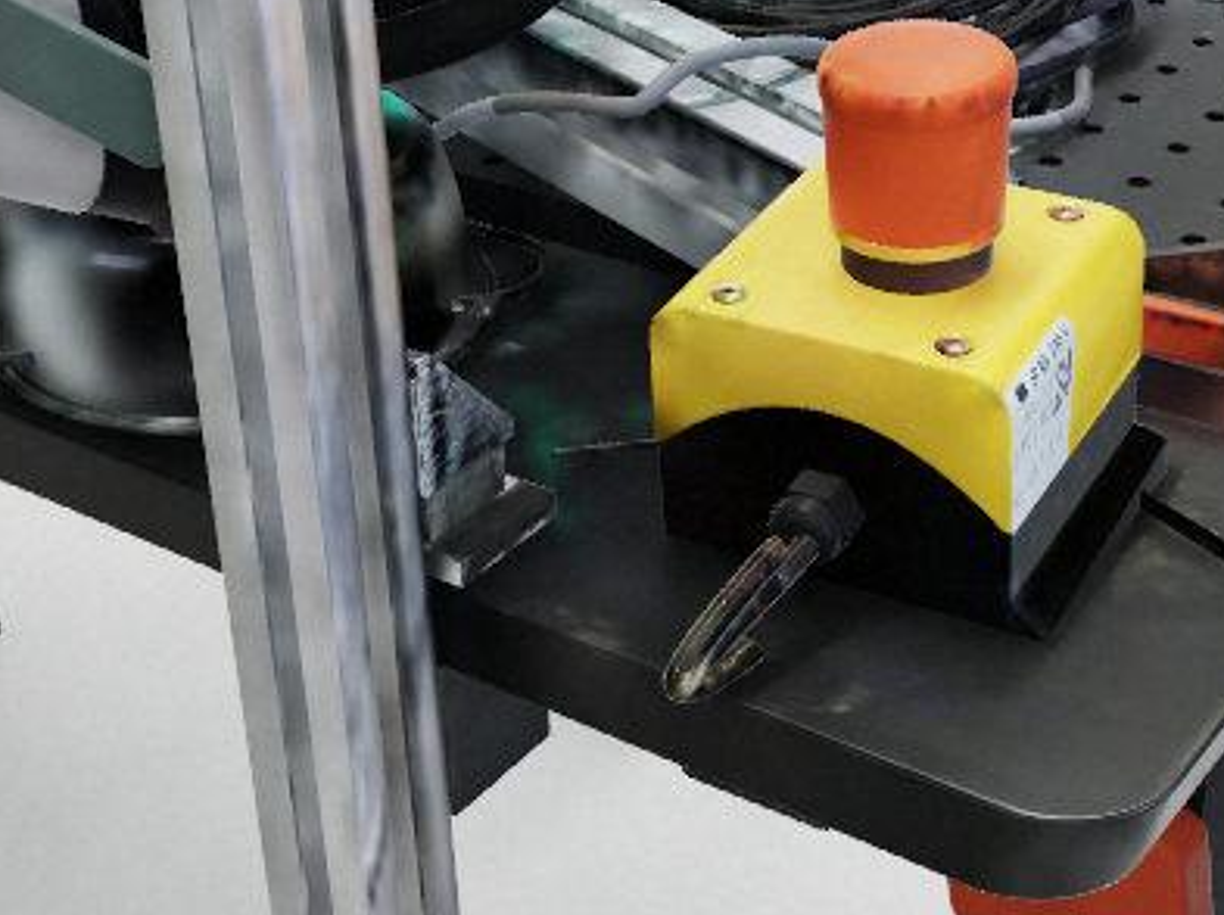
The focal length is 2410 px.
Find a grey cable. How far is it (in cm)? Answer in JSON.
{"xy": [649, 94], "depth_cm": 55.7}
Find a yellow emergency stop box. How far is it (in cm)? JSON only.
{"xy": [801, 371], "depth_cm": 45.8}
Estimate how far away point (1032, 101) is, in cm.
65.7
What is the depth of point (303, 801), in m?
0.503
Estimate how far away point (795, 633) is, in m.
0.469
